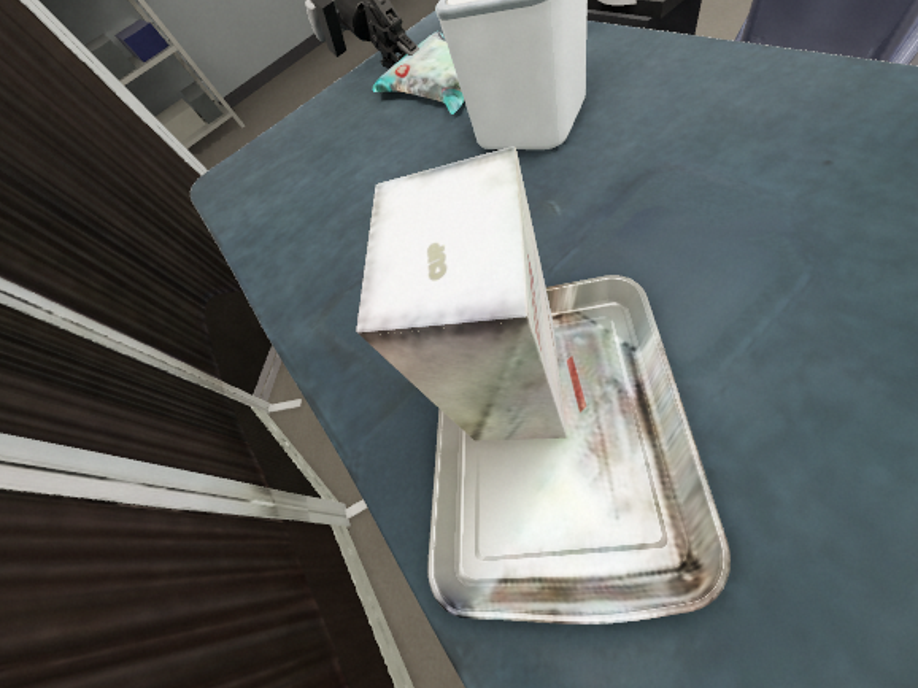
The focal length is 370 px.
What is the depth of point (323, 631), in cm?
71.1
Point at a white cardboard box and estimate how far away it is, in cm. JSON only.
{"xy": [442, 312], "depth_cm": 15.7}
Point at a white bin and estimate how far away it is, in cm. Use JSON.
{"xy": [520, 86], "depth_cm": 42.0}
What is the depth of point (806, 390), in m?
0.271
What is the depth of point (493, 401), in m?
0.233
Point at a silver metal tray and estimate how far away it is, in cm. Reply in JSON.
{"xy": [575, 525], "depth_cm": 26.7}
